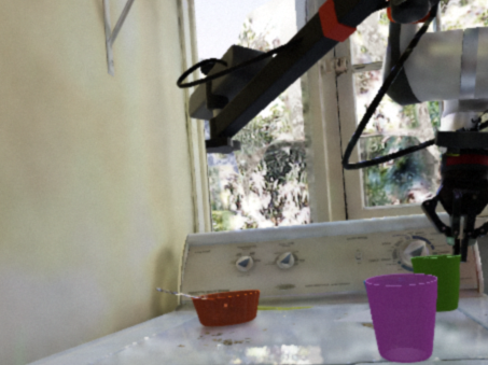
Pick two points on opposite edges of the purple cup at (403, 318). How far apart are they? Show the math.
True span ≈ 6.4 cm
Endpoints: (371, 318), (434, 318)
Apparent span = 434 - 371 = 63 px
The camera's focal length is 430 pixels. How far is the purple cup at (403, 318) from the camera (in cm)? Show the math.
Distance from the camera = focal length · true span / apparent span = 430 · 6.4 / 63 = 43.7 cm
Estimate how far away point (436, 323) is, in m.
0.63
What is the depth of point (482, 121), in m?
0.65
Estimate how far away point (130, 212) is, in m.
0.95
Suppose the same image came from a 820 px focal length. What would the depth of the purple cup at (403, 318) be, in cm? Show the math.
Distance from the camera = focal length · true span / apparent span = 820 · 6.4 / 63 = 83.3 cm
